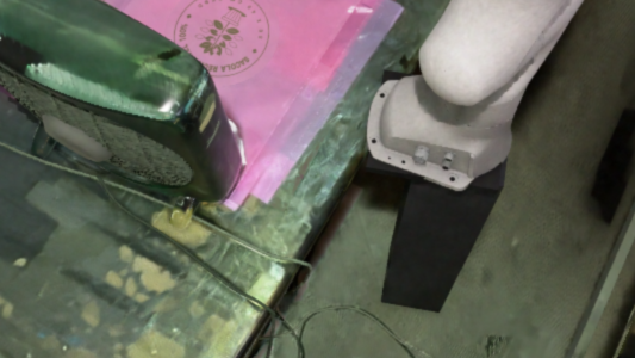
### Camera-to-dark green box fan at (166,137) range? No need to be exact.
About 1.1m.

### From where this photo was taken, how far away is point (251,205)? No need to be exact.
About 1.4m from the camera.

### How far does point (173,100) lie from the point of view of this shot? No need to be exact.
The camera is 1.0m from point (173,100).

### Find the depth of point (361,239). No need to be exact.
I'd estimate 2.2m.

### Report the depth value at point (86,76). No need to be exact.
1.1m, roughly.

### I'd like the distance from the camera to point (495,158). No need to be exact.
Roughly 1.4m from the viewpoint.

